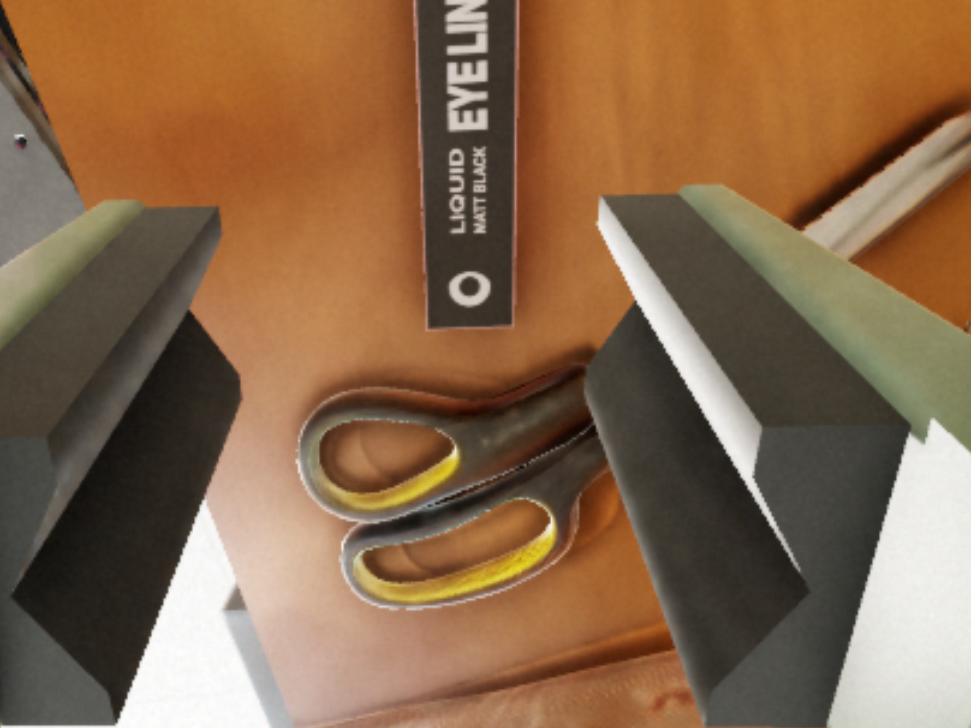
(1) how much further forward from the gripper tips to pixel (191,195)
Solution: 16 cm or so.
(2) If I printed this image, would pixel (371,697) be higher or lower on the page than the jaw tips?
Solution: Pixel (371,697) is lower in the image.
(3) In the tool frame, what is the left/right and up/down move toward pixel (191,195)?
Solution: Aligning the claw with pixel (191,195) in the gripper's own frame takes 6 cm to the left and 3 cm down.
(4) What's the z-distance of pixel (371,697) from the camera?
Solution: Its depth is about 34 cm.
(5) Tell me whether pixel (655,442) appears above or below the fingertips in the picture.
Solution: In the picture, pixel (655,442) is below the fingertips.
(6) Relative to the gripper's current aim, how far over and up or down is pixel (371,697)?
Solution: Adjust 1 cm to the left and 21 cm down.
